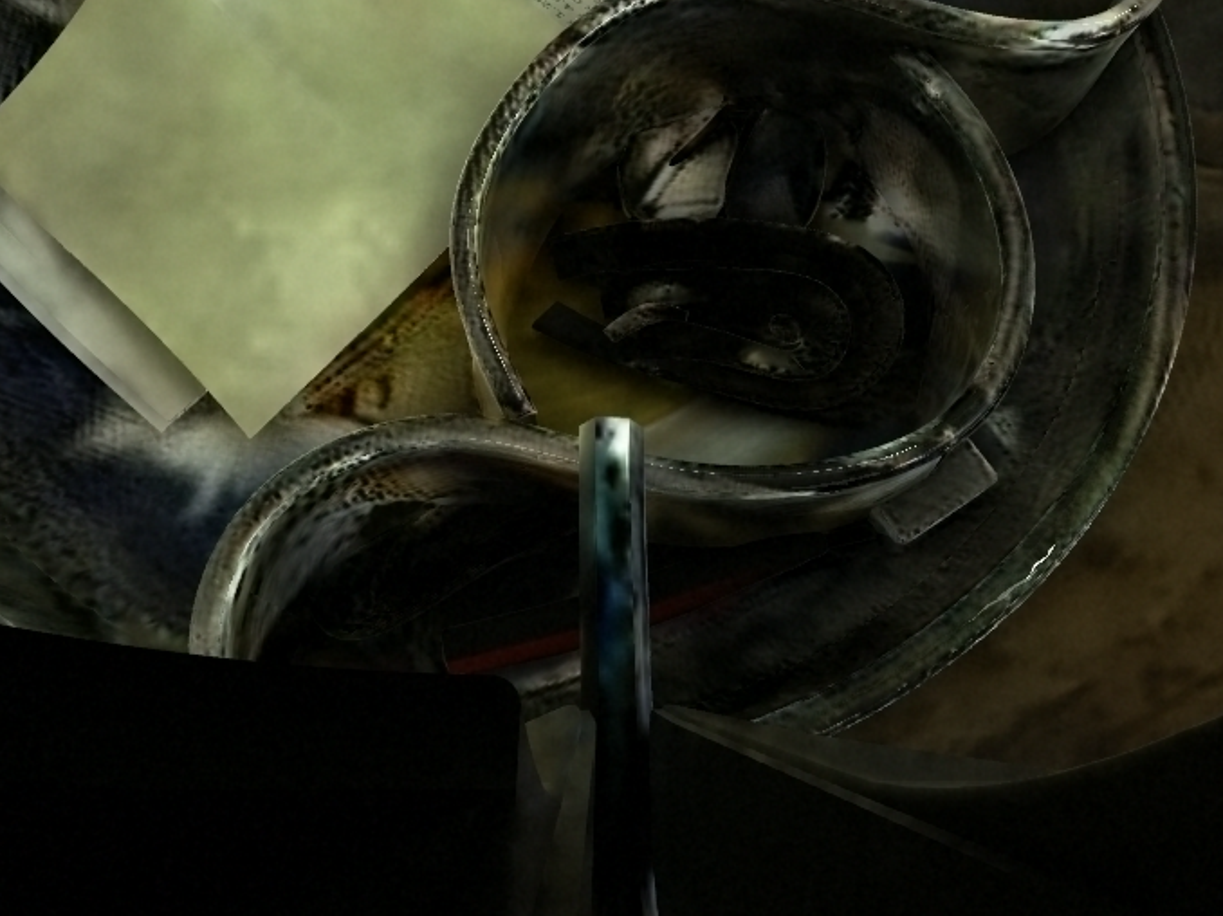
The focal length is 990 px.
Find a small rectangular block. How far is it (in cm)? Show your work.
Position in the image: (908, 518)
Opposite edges: (883, 533), (983, 458)
Span in the image = √((983 - 883)² + (533 - 458)²) = 125 px
True span ≈ 2.3 cm
Depth = focal length · true span / span in the image = 990 · 2.3 / 125 = 18.2 cm
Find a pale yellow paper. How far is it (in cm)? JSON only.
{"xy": [374, 56], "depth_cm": 21.7}
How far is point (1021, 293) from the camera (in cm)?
16.7
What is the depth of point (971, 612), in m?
0.158
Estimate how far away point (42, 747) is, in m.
0.022
